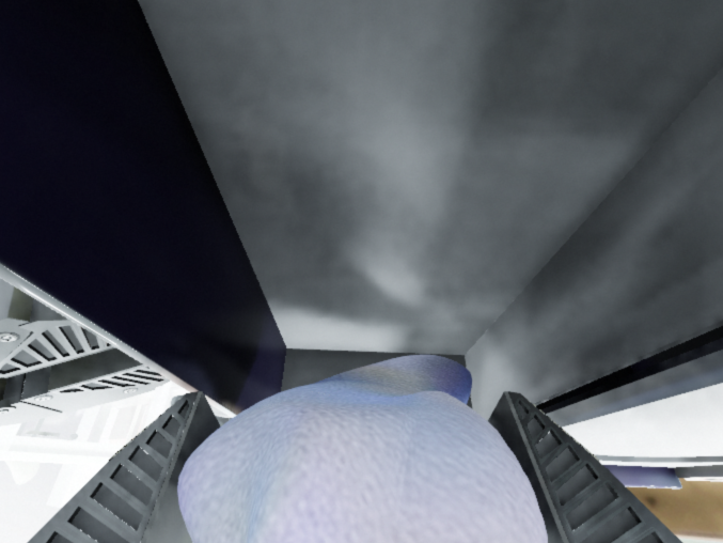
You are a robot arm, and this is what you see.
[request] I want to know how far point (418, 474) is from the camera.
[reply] About 65 millimetres
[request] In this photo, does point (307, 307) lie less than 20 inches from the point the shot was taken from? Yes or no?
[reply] Yes
